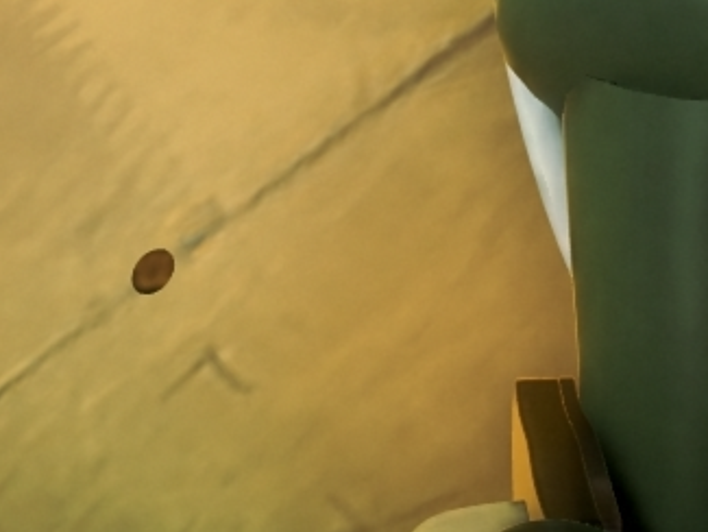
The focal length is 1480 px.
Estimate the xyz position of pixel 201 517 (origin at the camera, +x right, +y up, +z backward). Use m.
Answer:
(-0.020, -0.033, -0.193)

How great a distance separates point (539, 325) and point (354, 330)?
0.02 meters

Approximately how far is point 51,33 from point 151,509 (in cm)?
6.3

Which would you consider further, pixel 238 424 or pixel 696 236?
pixel 238 424

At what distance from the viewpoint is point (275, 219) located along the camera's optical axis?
19.3 centimetres

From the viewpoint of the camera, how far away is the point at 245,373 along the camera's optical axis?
19.3 centimetres

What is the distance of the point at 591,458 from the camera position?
0.469 ft

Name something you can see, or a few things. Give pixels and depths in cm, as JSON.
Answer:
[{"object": "green handle", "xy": [680, 70], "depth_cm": 14.0}]

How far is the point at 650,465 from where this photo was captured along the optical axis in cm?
15.0

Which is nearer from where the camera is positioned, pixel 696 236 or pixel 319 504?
pixel 696 236

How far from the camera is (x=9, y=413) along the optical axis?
7.60 inches

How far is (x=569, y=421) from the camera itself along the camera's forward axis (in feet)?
0.50

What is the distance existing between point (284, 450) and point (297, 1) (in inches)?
2.30

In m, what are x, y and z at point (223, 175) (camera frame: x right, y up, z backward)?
(-0.017, 0.012, -0.193)

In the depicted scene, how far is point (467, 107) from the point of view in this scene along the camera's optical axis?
0.632 feet

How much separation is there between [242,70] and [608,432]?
0.235ft

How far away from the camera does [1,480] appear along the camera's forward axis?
193mm
